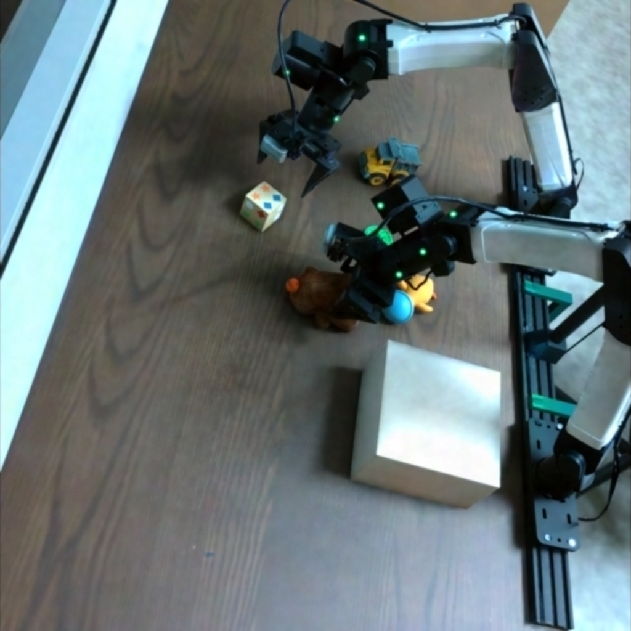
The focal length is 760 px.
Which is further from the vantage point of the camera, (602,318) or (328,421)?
(602,318)

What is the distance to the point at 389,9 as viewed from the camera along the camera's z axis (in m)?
1.681

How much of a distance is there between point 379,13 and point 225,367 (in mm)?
976

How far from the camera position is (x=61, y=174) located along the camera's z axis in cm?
82.8

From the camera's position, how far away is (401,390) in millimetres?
1062

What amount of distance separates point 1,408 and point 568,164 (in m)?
0.937

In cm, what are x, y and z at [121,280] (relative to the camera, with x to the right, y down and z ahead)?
(-29.2, -5.3, 113.7)

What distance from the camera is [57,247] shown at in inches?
36.73

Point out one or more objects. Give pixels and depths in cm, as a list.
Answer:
- toy cube [264,210]: 122.5 cm
- white box [419,406]: 105.8 cm

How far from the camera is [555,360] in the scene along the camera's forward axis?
4.181ft

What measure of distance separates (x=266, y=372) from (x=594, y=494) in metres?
1.348

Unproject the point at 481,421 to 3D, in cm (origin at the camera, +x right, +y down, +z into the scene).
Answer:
(23.6, 15.0, 107.7)

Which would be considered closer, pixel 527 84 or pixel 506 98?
pixel 527 84

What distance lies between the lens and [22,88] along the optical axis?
0.759 m

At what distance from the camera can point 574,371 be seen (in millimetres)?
2306

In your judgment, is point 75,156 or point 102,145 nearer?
point 75,156

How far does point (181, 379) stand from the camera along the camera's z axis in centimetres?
108.3

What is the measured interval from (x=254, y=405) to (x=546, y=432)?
1.499 feet
